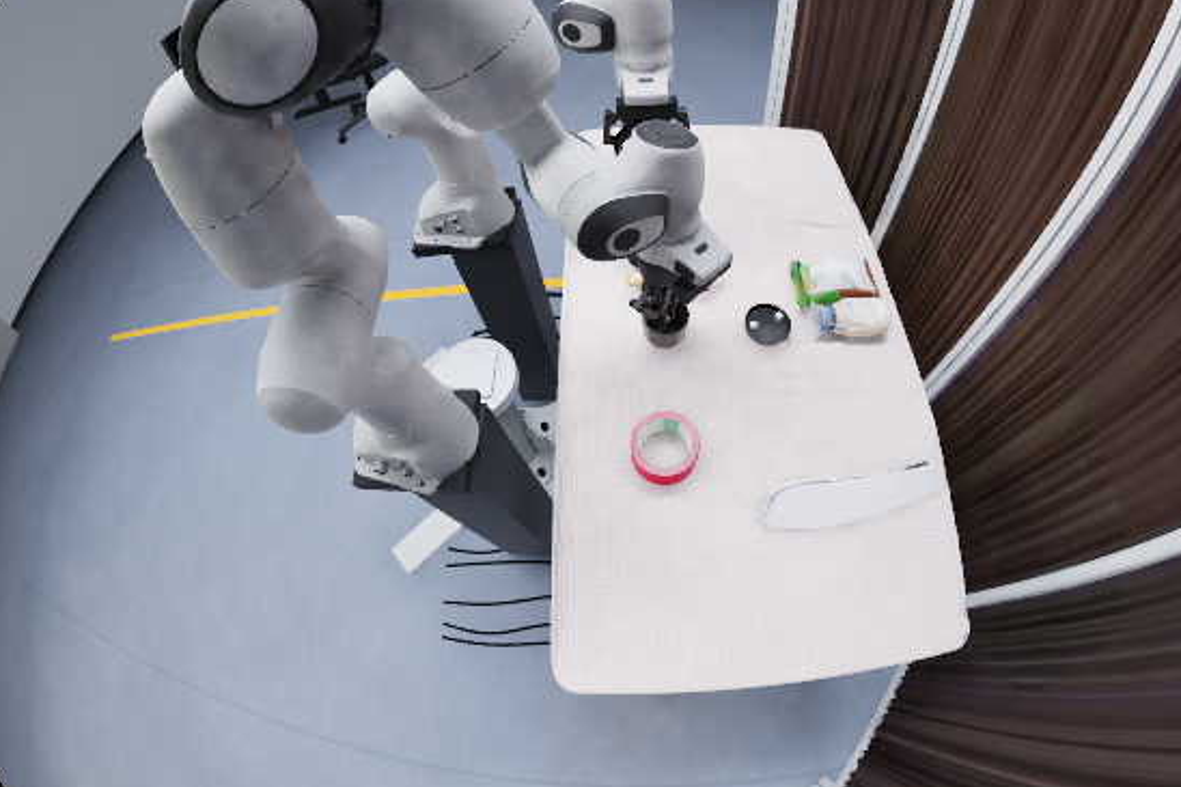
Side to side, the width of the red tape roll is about 97 millimeters.
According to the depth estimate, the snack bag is 806 millimeters from the camera.
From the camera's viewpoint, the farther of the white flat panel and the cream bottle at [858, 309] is the cream bottle.
